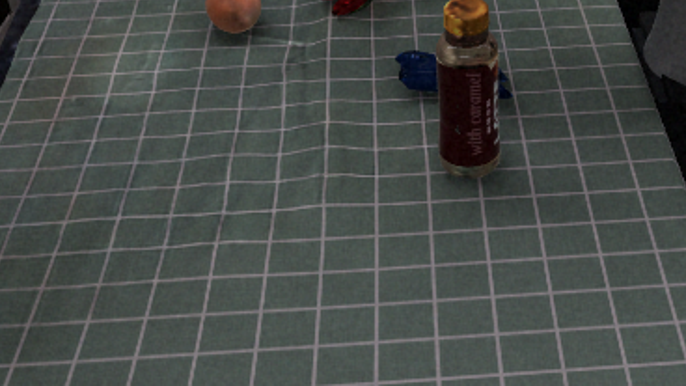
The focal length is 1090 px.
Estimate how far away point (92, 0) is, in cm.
130.6
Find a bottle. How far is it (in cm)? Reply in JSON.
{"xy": [472, 138], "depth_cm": 98.2}
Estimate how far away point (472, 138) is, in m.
0.982
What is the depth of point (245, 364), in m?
0.847
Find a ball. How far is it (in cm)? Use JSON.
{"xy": [233, 0], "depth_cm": 119.8}
